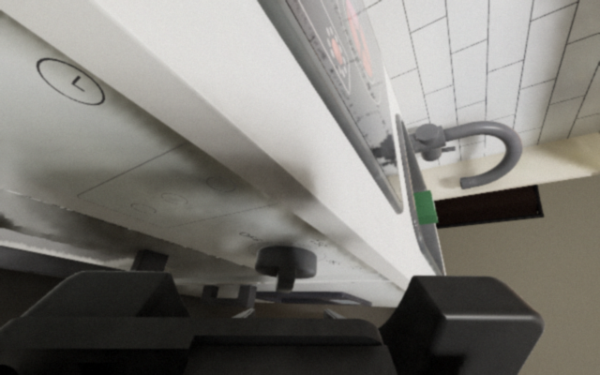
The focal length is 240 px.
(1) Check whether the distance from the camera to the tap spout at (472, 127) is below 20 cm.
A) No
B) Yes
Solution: A
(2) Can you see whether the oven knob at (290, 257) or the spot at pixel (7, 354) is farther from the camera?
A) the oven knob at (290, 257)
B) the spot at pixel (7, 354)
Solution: A
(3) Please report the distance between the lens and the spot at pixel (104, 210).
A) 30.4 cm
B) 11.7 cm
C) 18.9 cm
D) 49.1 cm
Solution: B
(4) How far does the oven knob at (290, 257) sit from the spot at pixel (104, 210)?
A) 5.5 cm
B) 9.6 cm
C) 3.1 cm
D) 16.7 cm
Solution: B
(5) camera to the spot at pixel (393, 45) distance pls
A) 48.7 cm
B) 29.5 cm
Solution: B
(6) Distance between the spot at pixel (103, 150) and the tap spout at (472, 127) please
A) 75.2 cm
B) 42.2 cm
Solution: B
